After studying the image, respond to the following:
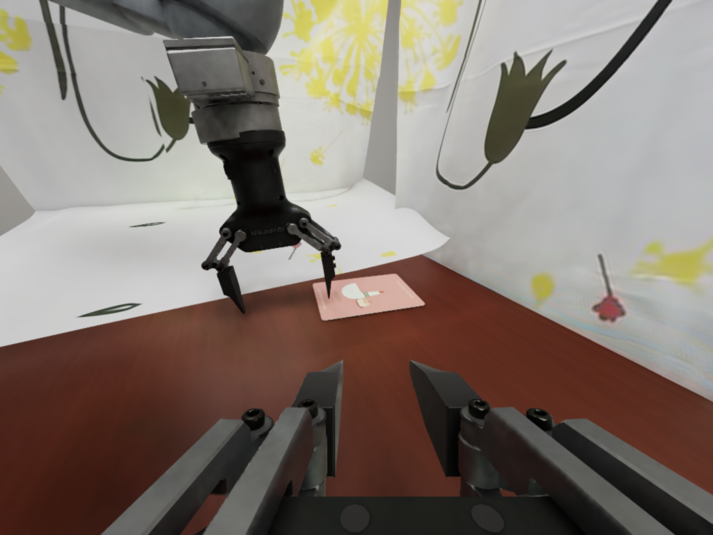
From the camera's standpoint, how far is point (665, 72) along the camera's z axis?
20.1cm

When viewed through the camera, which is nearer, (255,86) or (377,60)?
(255,86)

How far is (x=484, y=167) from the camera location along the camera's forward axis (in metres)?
0.35

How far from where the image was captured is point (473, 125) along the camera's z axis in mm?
353

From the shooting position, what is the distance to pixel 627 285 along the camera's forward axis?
0.801ft

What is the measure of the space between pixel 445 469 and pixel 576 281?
0.29 metres

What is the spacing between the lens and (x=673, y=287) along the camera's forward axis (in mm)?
218

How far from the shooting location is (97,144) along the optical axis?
472mm

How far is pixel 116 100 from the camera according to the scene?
44.0 cm

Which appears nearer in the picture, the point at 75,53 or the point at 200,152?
the point at 75,53

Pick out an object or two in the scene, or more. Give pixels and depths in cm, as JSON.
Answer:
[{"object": "pink card", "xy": [351, 304], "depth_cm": 33.7}]

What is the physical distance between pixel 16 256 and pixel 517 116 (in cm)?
67.7

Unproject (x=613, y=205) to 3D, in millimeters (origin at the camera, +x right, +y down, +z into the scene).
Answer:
(237, -58, 244)

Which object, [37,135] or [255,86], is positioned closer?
[255,86]

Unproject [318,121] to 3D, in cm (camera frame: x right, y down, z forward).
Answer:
(-8.4, -32.2, 58.1)

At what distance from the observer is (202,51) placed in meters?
0.15

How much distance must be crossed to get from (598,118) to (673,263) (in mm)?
141

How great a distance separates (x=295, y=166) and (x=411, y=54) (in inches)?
12.95
